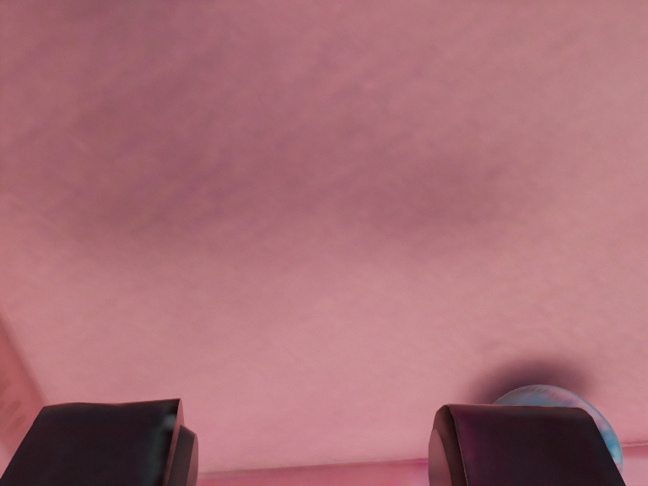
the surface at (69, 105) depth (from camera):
15.4 centimetres
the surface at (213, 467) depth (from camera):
25.1 centimetres
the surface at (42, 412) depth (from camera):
13.4 centimetres
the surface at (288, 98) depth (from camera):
15.6 centimetres
